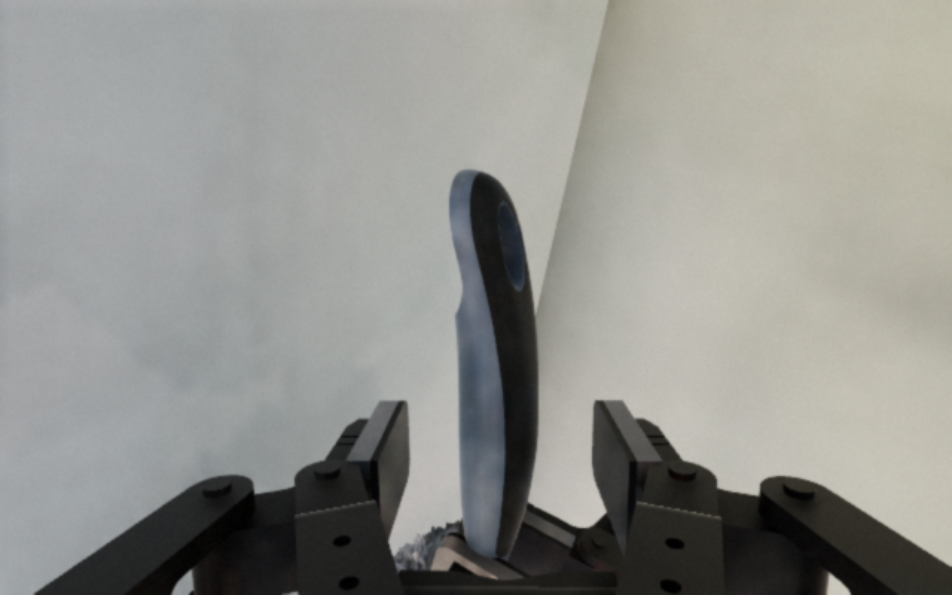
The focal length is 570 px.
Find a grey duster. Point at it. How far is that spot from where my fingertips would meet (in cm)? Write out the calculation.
Where the fingertips would meet: pixel (500, 441), depth ≈ 14.8 cm
Grey duster: pixel (485, 510), depth ≈ 16.5 cm
Forward = object depth - fingertip depth = 16.5 - 14.8 = 1.7 cm
Right of the fingertips ≈ -0.4 cm
Down from the fingertips ≈ 2.5 cm
Distance = √(forward² + right² + down²) = √(1.7² + (-0.4)² + 2.5²) = 3.0 cm
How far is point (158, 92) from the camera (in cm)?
13.9
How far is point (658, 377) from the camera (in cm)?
48.1
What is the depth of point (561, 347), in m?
0.52
